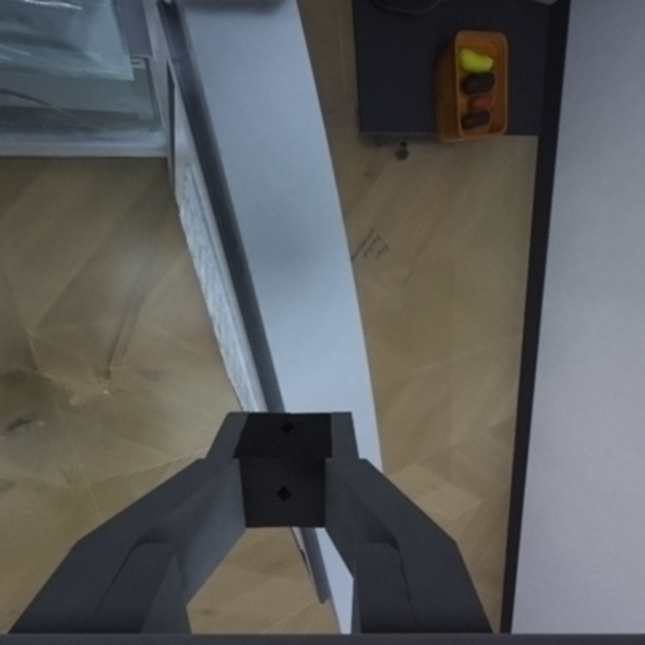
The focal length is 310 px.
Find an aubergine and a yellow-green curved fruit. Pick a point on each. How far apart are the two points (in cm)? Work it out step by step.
Aubergine: at (482, 81), depth ≈ 85.6 cm
Yellow-green curved fruit: at (467, 61), depth ≈ 84.9 cm
Difference across the image ≈ 6.5 cm
Depth difference = 85.6 − 84.9 = 0.7 cm
Distance = √(difference across the image² + depth difference²) = √(6.5² + 0.7²) = 6.5 cm
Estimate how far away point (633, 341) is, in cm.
103.8
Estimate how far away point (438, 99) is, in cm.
91.4
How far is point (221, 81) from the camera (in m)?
0.169
